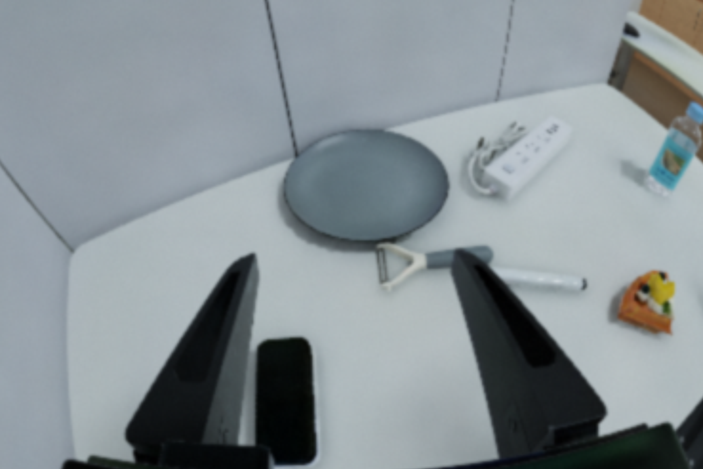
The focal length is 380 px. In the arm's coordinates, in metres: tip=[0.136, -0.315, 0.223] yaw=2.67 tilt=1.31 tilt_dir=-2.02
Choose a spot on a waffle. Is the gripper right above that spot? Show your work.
Waffle: pixel (656, 311)
Going straight down, the gripper lands at: (364, 436)
Error right in the picture ≈ 0.357 m
Error up in the picture ≈ 0.079 m
Picture right, in the arm's axes = (cos(yaw), sin(yaw)) = (cos(2.67), sin(2.67)) = (-0.891, 0.454)
Picture up, in the arm's axes = (-sin(yaw), cos(yaw)) = (-0.454, -0.891)
Move = error right × picture right + error up × picture up = 0.357 × (-0.891, 0.454) + 0.079 × (-0.454, -0.891) = (-0.354, 0.092) m
Goal = tip + move = (0.136, -0.315) + (-0.354, 0.092) = (-0.218, -0.223) m
Distance to move = √((-0.354)² + 0.092²) = 0.366 m
Lined up (within 0.02 m)? 0.366 ≥ 0.02, so no
